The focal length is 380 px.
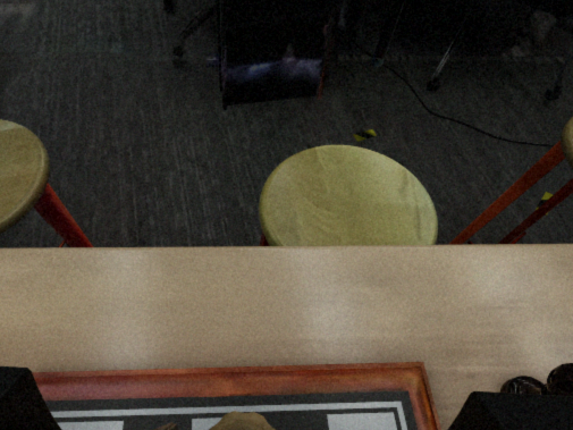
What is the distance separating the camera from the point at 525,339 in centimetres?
28.9

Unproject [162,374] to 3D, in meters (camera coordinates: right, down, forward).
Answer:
(-0.079, 0.101, 0.225)

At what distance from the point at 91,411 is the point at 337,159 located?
0.68 metres

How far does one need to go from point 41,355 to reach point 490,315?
1.049 ft

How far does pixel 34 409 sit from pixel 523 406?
64mm

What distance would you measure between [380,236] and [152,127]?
4.573 ft

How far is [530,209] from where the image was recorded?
1725mm

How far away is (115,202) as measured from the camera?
1495mm

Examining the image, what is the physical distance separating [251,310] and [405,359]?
0.11 meters

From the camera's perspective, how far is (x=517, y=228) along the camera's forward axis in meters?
1.43

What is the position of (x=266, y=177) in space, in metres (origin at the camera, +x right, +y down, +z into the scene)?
(-0.107, -0.149, 1.664)

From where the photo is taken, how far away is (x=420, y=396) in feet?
0.78

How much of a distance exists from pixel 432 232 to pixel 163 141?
134.2 centimetres

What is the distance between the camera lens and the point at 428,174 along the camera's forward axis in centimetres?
178.1

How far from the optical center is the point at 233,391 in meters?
0.22

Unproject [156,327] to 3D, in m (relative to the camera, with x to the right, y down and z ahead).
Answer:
(-0.095, 0.081, 0.257)

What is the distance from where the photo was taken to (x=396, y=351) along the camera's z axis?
0.889 ft

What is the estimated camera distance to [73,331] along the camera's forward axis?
24.7cm
